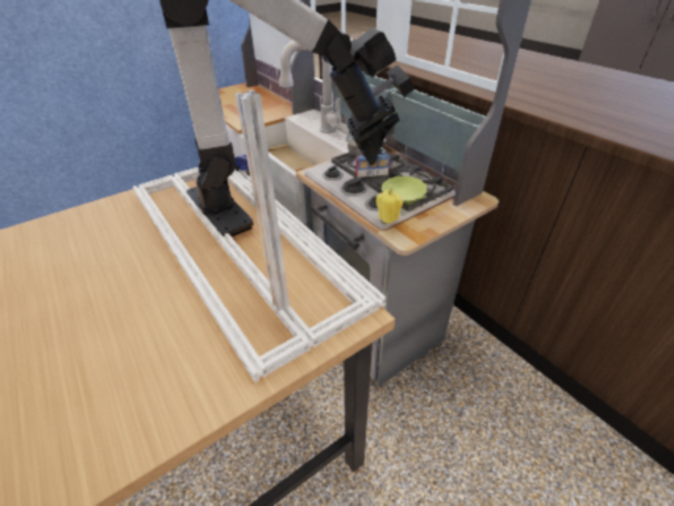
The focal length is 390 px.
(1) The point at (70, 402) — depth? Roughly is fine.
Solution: 52 cm.
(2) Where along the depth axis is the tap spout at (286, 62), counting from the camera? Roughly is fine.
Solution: 99 cm.
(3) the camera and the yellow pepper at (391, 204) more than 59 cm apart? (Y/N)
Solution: Y.
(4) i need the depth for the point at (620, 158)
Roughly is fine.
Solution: 75 cm.
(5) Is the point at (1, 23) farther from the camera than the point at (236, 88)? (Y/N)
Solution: N.
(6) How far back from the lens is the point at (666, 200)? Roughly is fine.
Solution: 72 cm.
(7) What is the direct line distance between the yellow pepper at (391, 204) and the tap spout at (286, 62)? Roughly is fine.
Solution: 52 cm.
